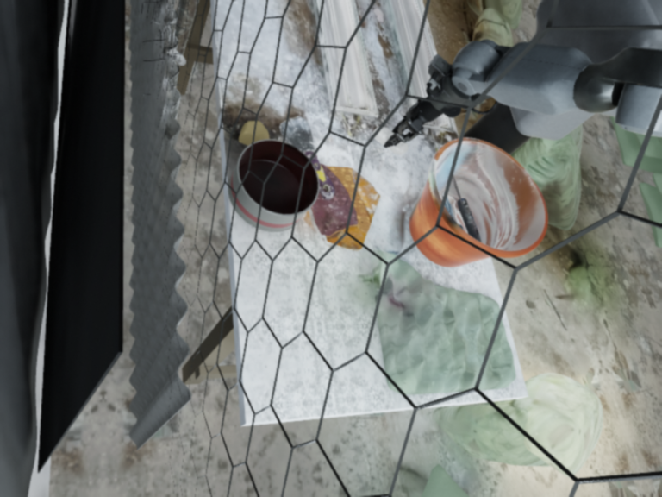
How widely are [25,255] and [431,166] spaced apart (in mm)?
778

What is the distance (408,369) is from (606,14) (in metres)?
0.80

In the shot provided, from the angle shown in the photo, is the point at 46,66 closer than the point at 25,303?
No

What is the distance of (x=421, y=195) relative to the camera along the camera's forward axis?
1191 mm

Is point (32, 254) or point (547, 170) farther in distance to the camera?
point (547, 170)

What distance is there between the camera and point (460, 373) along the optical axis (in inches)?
44.59

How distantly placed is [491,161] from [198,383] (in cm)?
112.6

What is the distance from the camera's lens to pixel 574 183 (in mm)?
2610

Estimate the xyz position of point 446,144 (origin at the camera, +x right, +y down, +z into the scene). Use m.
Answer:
(0.243, -0.218, 1.155)

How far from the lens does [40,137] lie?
1.32 meters

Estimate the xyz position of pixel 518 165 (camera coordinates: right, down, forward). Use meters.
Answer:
(0.416, -0.184, 1.223)

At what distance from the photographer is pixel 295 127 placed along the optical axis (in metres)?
1.23

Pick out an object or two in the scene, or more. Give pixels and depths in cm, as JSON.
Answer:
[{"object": "black handled putty knife", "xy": [471, 225], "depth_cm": 125.7}]

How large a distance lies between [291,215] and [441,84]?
382mm

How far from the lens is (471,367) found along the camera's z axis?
1.15 meters

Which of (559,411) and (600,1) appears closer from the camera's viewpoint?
(600,1)

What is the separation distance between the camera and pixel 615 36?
3.514ft

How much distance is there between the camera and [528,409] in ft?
5.76
